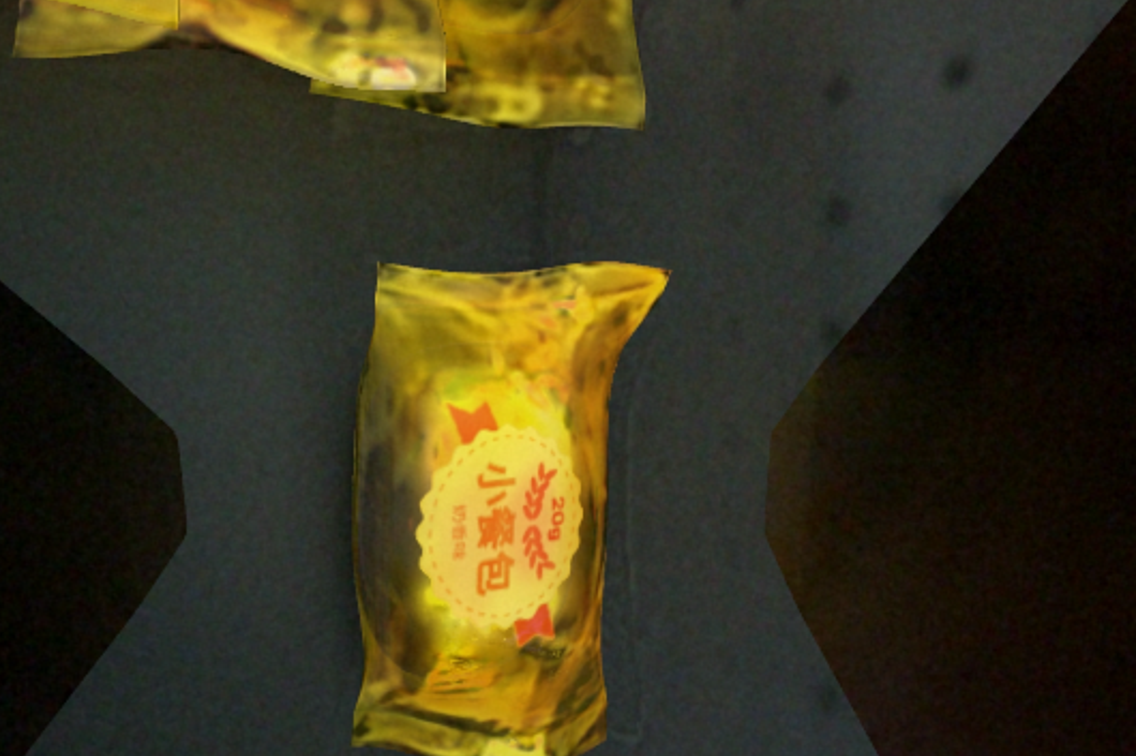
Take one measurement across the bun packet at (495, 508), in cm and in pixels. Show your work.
Physical span ≈ 5.7 cm
Edges: (353, 489), (608, 524)
Apparent span = sqrt((608 - 353)^2 + (524 - 489)^2) = 257 px
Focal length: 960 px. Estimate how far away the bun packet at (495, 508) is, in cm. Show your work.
Depth = focal length * physical span / apparent span = 960 * 5.7 / 257 = 21.3 cm
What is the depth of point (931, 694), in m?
0.062
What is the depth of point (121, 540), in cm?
8.4
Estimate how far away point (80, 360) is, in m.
0.077
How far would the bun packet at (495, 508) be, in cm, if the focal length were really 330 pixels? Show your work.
Depth = focal length * physical span / apparent span = 330 * 5.7 / 257 = 7.3 cm
